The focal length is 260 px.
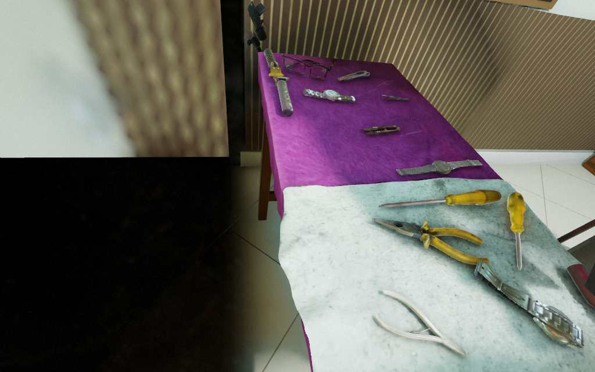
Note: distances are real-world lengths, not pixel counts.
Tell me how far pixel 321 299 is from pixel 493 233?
304 mm

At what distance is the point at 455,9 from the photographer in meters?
1.068

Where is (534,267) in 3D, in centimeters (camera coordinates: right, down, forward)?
(34.0, 11.6, 37.2)

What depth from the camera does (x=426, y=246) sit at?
354 millimetres

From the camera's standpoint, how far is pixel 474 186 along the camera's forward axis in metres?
0.471

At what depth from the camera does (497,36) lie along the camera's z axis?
3.892 feet

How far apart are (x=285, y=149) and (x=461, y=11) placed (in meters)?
1.138

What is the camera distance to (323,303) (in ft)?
0.954

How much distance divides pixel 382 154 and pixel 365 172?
7.4 cm

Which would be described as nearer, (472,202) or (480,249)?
(480,249)

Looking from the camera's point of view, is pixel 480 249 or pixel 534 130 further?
pixel 534 130

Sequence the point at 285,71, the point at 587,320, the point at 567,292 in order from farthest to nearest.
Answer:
the point at 285,71 → the point at 567,292 → the point at 587,320

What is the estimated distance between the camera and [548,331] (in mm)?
301

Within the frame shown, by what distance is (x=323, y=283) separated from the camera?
309mm

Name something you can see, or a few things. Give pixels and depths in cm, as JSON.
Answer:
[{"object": "black tripod", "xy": [258, 29], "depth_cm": 87.0}, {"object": "long yellow screwdriver", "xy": [479, 196], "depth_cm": 42.3}, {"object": "white faced silver watch", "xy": [340, 97], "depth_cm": 61.2}, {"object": "grey trimmer", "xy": [289, 108], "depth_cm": 52.7}, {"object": "metal cuticle nippers", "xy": [455, 347], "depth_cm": 27.7}, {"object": "yellow needle nose pliers", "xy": [414, 229], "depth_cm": 36.9}]

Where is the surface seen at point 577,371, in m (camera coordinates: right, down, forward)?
(0.306, 0.202, 0.284)

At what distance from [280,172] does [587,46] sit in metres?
1.846

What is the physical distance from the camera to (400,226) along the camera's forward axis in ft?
1.231
